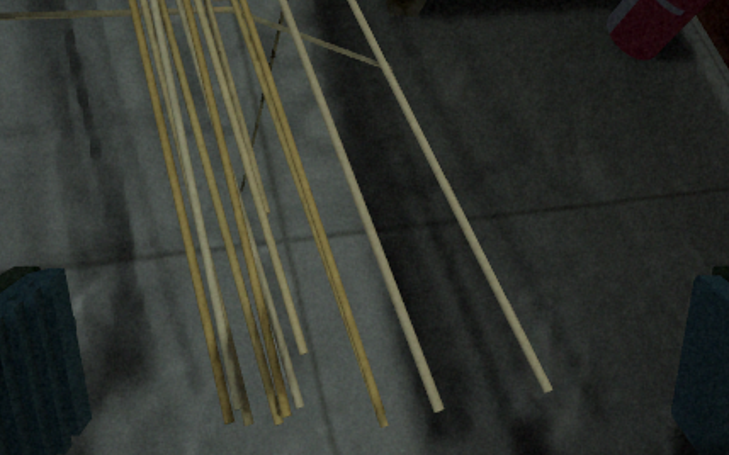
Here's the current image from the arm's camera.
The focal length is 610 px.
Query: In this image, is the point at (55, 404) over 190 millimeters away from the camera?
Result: No.
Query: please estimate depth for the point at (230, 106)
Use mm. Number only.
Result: 231
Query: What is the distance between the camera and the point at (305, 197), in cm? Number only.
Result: 22
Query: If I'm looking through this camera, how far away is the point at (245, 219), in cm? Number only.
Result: 22
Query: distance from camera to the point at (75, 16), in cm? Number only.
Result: 24
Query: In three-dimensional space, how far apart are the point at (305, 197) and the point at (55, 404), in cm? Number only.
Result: 15
